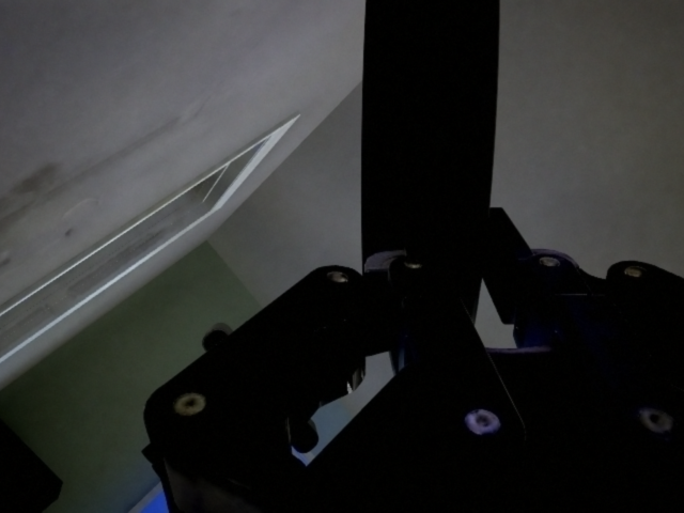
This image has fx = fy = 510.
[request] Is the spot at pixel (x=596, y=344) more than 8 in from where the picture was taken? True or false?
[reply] False
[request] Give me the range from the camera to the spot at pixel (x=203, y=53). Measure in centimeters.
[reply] 52.0 cm
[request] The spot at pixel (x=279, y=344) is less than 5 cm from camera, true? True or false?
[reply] False
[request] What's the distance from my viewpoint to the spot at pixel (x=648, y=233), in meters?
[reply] 1.184 m
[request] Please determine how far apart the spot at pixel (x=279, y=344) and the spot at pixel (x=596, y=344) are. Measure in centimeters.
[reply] 5.8 cm
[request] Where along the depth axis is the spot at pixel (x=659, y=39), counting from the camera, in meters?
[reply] 0.914 m
